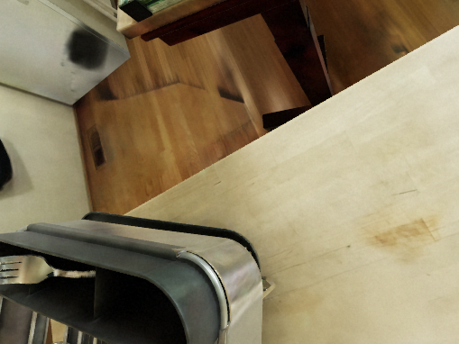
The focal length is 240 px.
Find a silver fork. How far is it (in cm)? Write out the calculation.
Position in the image: (33, 271)
Opposite edges: (35, 254), (36, 283)
Size in the image = √((36 − 35)² + (283 − 254)²) = 29 px
Physical size ≈ 2.7 cm
Depth = focal length × physical size ÷ size in the image = 240 × 2.7 ÷ 29 = 22.3 cm
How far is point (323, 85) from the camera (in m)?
0.80
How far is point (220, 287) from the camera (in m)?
0.18
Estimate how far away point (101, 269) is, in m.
0.20
